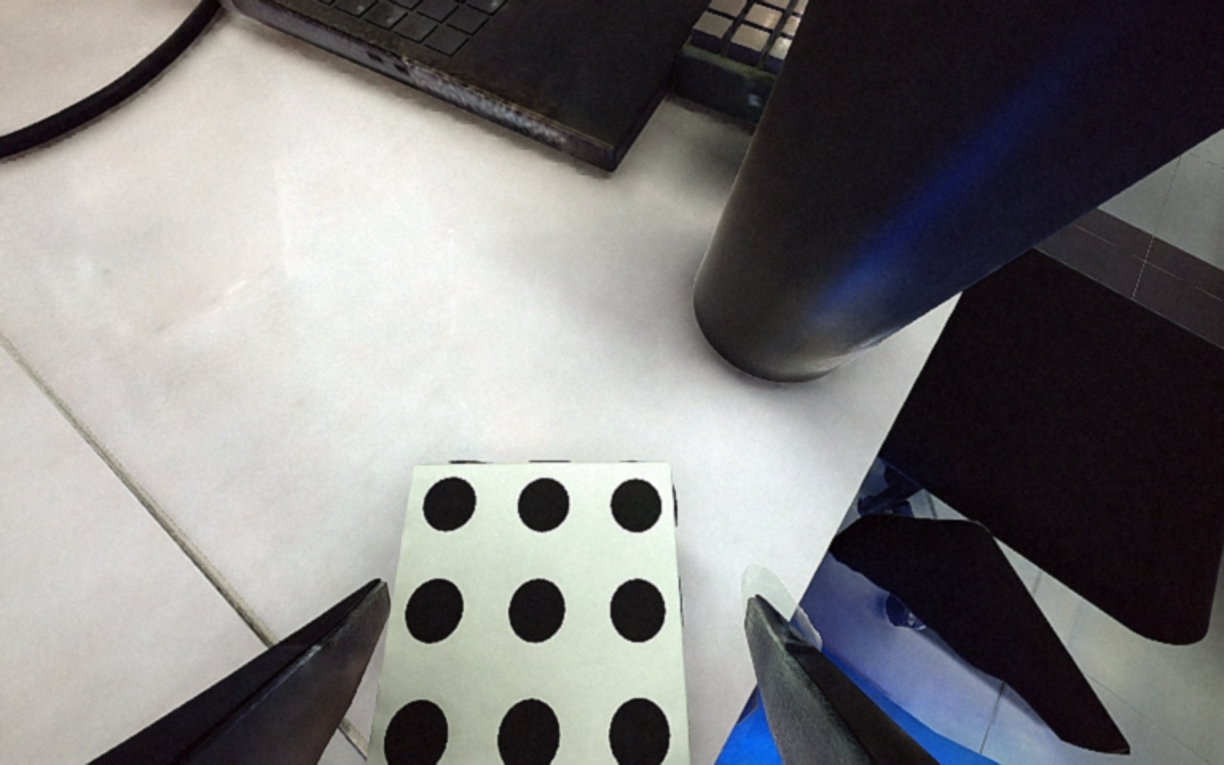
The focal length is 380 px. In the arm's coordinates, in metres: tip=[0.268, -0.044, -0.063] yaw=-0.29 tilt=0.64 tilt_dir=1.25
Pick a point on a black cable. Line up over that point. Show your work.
Black cable: pixel (145, 74)
Spot straight below the gripper: (571, 597)
Offset right in the picture ~ -0.230 m
Offset up in the picture ~ 0.230 m
Picture right, in the arm's axes = (cos(yaw), sin(yaw)) = (cos(-0.29), sin(-0.29)) = (0.958, -0.286)
Picture up, in the arm's axes = (-sin(yaw), cos(yaw)) = (0.286, 0.958)
Move = offset right * picture right + offset up * picture up = -0.230 * (0.958, -0.286) + 0.230 * (0.286, 0.958) = (-0.155, 0.286) m
Goal = tip + move = (0.268, -0.044) + (-0.155, 0.286) = (0.113, 0.242) m
Distance to move = sqrt((-0.155)**2 + 0.286**2) = 0.325 m
Lined up to begin with (within 0.02 m)? 0.325 >= 0.02, so no
